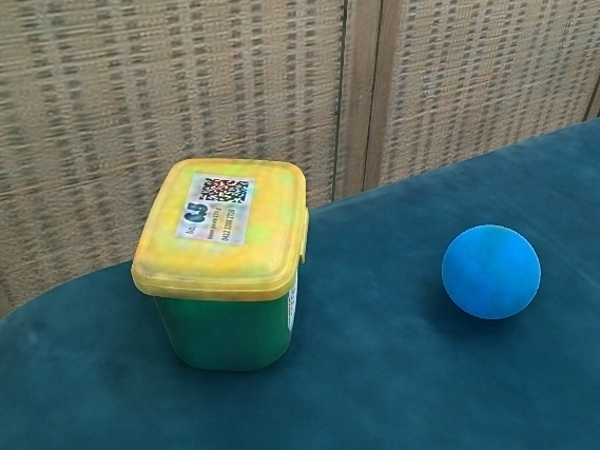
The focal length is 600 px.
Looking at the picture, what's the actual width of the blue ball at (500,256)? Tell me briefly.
Looks like 5.0 centimeters.

